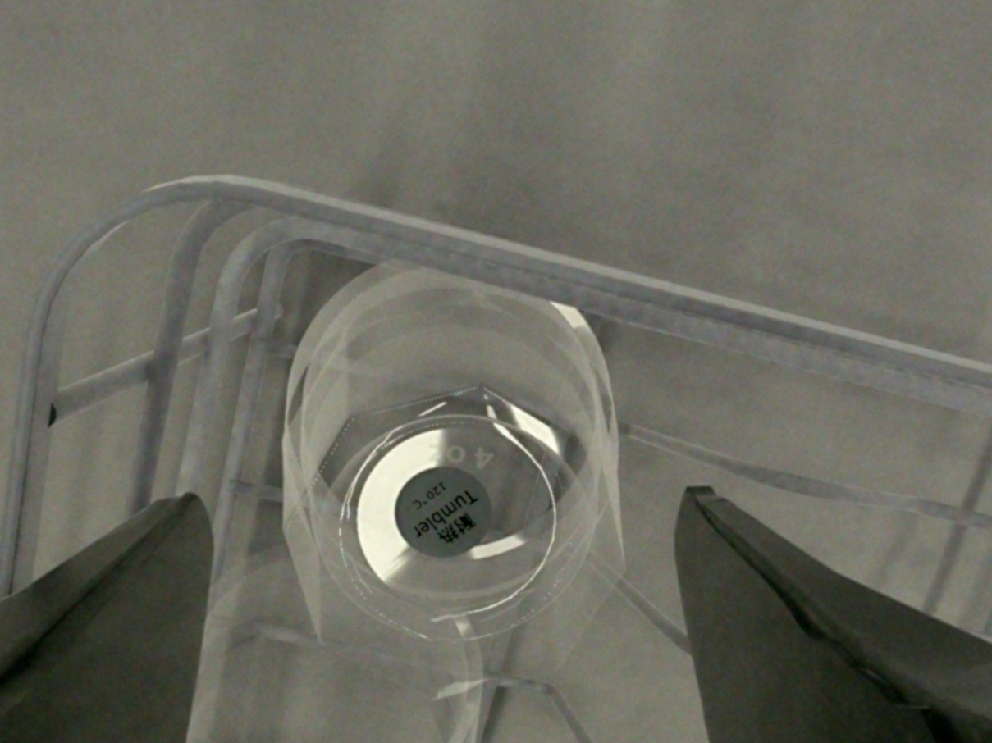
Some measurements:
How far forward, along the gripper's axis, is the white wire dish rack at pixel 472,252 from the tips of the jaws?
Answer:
0.010 meters
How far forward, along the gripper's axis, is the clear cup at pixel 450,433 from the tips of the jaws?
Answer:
0.015 meters
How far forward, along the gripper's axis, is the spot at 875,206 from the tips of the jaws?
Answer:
0.106 meters
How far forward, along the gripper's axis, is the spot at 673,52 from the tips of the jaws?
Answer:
0.123 meters
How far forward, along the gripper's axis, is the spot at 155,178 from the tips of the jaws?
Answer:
0.105 meters
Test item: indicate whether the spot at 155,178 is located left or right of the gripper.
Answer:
Left
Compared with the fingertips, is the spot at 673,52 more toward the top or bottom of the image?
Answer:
Top
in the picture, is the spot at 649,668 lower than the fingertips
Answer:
Yes
